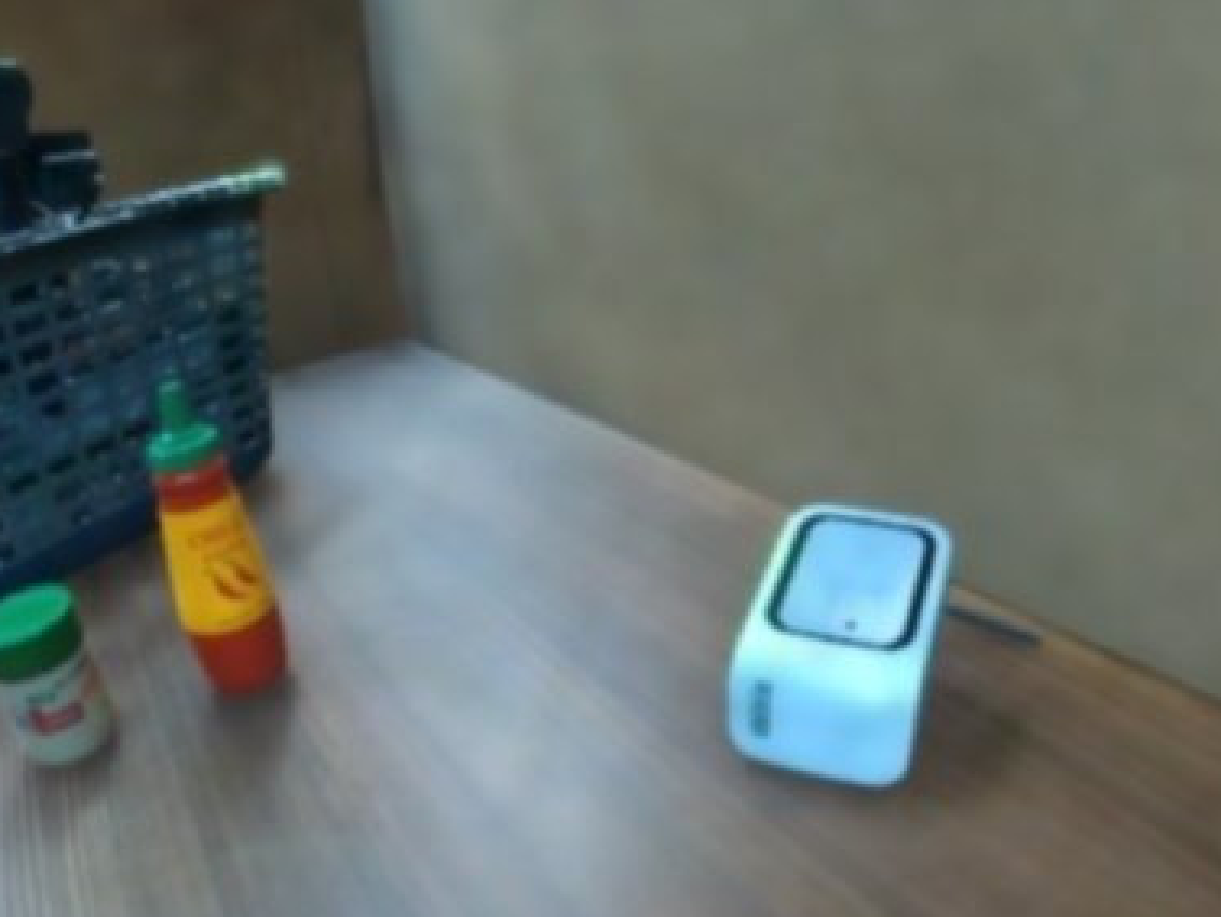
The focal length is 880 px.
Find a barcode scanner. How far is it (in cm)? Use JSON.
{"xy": [869, 597], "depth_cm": 45.9}
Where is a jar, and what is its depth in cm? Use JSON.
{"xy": [50, 724], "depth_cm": 37.1}
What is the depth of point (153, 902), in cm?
31.4
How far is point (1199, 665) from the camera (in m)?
0.45
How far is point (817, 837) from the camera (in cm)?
37.4
